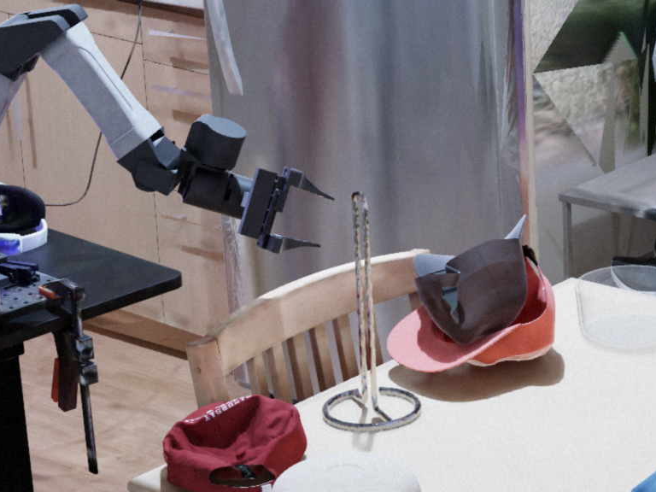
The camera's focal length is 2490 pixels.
distance the dark grey cap at column 494, row 271 and the metal stand at column 363, row 370
Answer in m. Reply in plain English. -> It comes to 0.23 m.
What's the range from the camera to the red cap at column 224, row 430, in m? Reply in plain English. -> Looks like 3.17 m.
what depth is the clear bowl at column 611, row 307 at
Answer in m. Reply in plain English. -> I'd say 3.44 m.
